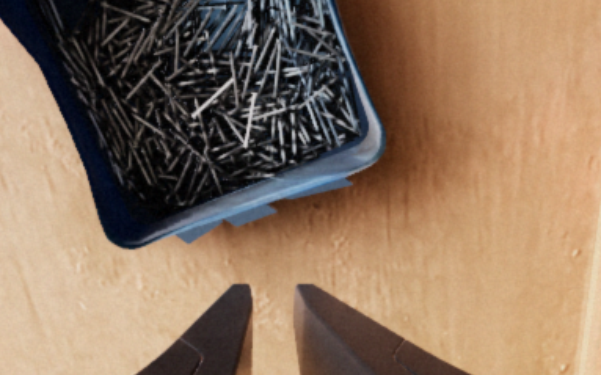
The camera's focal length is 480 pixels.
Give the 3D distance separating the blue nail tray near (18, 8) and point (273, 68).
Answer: 0.094 metres
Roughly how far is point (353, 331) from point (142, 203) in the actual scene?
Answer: 0.137 metres
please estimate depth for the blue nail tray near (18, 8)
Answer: 0.163 metres
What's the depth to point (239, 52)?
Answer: 0.182 metres
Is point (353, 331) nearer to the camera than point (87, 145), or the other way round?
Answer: point (353, 331)
